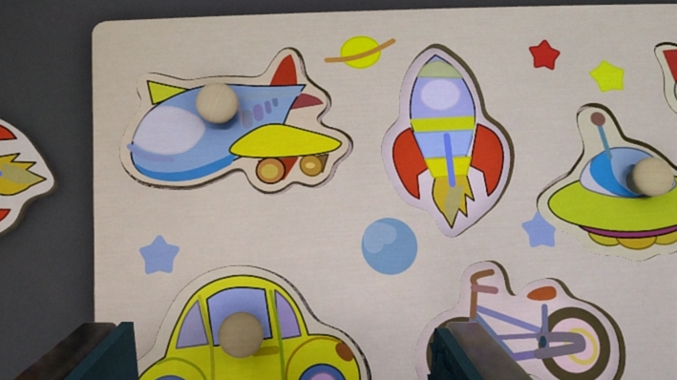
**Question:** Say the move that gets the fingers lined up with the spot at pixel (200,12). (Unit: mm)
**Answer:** I'd say 37 millimeters to the left and 85 millimeters up.

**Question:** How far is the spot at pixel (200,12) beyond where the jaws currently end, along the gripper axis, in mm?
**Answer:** 110 millimeters ahead.

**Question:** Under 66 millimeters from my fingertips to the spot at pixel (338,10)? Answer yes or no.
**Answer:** No

